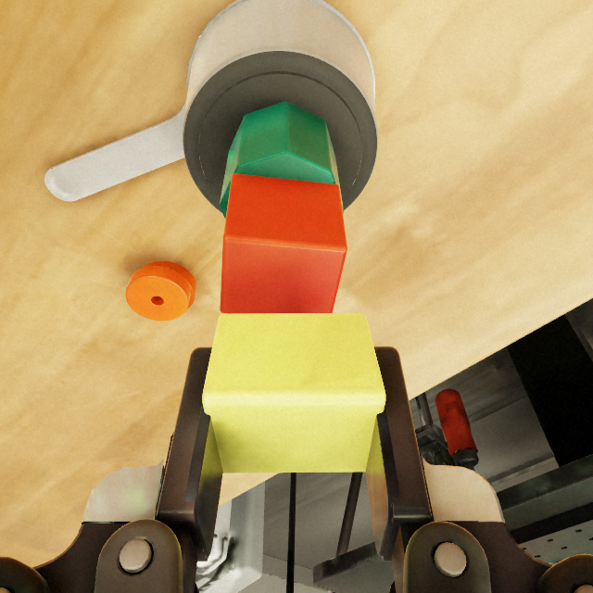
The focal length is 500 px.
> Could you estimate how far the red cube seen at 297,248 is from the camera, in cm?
12.8
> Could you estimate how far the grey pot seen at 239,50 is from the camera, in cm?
16.9
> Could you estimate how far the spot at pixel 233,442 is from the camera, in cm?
9.9
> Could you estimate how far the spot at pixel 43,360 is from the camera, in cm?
35.7
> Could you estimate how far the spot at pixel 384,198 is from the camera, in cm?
26.9
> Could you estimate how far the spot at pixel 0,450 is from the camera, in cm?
44.0
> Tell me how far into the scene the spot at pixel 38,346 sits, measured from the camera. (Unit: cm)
34.7
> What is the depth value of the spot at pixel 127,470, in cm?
8.8
